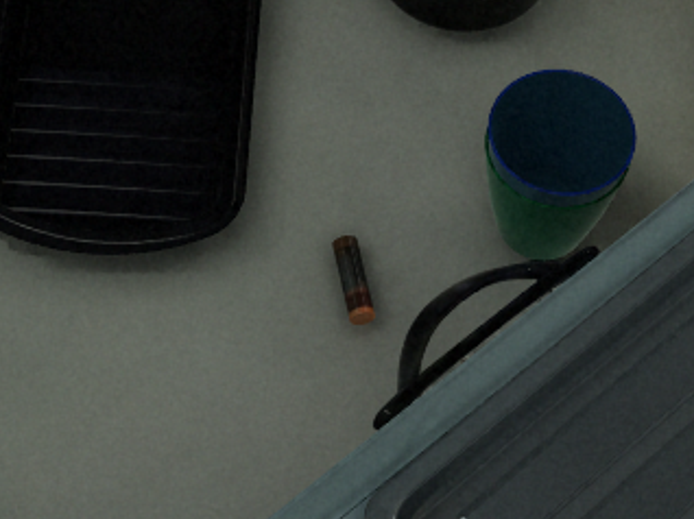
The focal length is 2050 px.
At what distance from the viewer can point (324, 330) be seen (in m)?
1.111

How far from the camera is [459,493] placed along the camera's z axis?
851mm

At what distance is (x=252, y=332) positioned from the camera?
1.109 m

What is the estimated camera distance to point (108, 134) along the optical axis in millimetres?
1164

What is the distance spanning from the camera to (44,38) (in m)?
1.197

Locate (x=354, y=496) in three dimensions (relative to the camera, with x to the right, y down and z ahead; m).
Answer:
(0.003, 0.097, 0.844)

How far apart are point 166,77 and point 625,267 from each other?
1.242ft

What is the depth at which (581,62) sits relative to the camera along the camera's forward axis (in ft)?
3.963

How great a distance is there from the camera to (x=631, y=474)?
85.7cm

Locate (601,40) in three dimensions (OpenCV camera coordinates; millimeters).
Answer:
(151, -130, 1217)

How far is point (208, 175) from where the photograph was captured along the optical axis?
1.154 m
